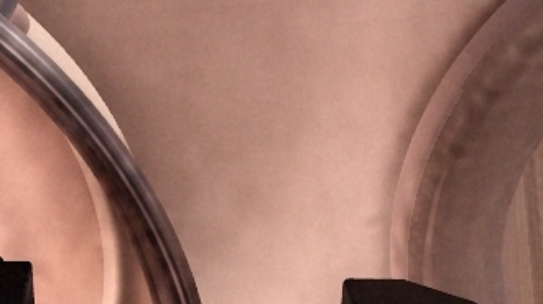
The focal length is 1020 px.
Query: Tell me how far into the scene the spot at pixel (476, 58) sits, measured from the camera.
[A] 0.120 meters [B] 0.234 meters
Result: A
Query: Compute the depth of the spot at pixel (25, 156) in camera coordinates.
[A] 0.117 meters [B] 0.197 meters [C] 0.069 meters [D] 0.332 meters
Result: A
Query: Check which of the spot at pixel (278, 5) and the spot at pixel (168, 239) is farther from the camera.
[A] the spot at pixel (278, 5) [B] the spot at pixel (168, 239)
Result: A
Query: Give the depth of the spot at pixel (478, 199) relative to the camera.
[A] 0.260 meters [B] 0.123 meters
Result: B
